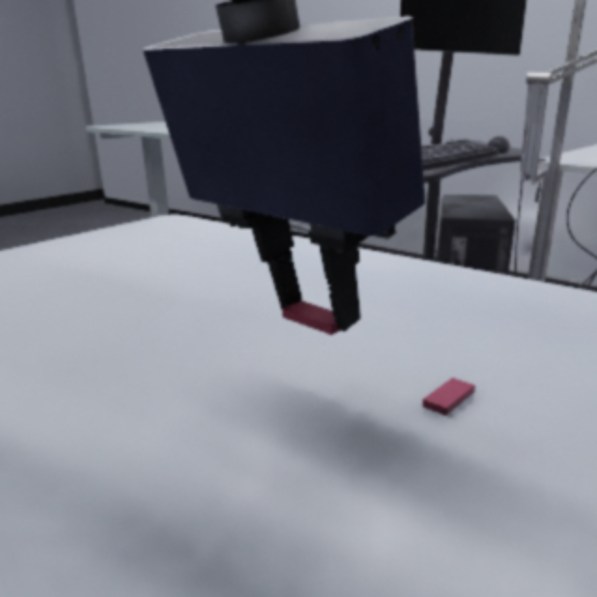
the keyboard located at (451, 152) camera distance:
60.9 inches.
3D distance between the dark pink domino located at (304, 315) and the keyboard located at (451, 152):
51.6 inches.
distance from the spot at pixel (350, 133) to the spot at pixel (478, 315):
14.0 inches.
camera-to-spot at pixel (577, 0) distance:
59.3 inches.
the spot at pixel (513, 483) behind the spot at pixel (350, 133) (depth):
2.5 inches.
the dark pink domino located at (304, 315) distance from viewpoint:
14.3 inches.
lens-to-spot at pixel (478, 315) distance:
22.0 inches.
closer to camera (the spot at pixel (481, 378) vs the spot at pixel (388, 478)):
The spot at pixel (388, 478).
